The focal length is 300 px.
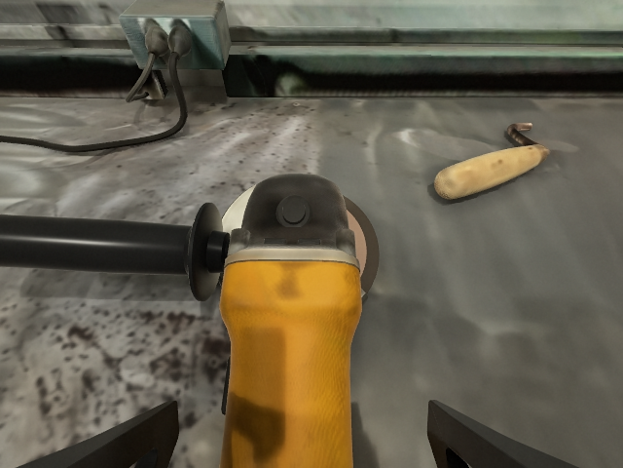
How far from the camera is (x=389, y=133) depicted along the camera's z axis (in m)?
0.359

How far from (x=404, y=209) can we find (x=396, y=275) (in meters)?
0.075

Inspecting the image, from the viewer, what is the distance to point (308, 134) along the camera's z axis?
355 mm

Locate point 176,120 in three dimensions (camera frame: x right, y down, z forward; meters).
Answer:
(-0.166, -0.140, 0.368)

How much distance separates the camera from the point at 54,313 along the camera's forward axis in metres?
0.215

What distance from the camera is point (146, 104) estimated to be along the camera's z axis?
0.388 meters

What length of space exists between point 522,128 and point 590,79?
145 millimetres

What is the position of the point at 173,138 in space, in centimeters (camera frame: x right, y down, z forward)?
(-15.9, -11.0, 34.4)

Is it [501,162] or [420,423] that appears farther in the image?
[501,162]

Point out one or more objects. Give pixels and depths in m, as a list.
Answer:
- black power cord [48, 145]: 0.322 m
- yellow angle grinder [295, 233]: 0.153 m

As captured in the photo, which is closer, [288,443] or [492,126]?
[288,443]

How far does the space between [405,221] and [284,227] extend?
0.509ft

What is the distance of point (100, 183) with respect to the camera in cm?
29.7

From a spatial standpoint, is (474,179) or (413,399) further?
(474,179)

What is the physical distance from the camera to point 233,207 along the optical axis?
235 millimetres

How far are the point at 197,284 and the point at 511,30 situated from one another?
0.466 m

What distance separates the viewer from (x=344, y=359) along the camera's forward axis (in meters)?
0.131

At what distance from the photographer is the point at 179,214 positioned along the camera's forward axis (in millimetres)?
274
